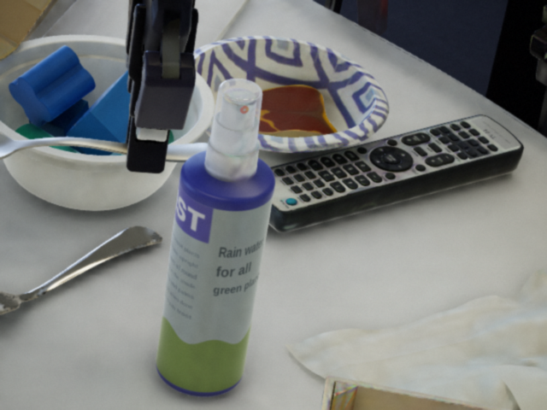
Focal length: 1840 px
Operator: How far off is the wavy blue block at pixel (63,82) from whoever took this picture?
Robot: 1180 millimeters
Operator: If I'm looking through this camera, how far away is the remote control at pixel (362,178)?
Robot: 1209 millimeters
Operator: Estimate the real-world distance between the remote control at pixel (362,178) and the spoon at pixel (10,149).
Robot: 259 millimeters
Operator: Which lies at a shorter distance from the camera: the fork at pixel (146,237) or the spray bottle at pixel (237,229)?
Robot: the spray bottle
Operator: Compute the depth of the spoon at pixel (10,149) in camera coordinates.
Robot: 1058 millimeters
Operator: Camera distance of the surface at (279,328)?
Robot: 1103 millimeters
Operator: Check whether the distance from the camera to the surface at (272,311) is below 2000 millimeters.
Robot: yes
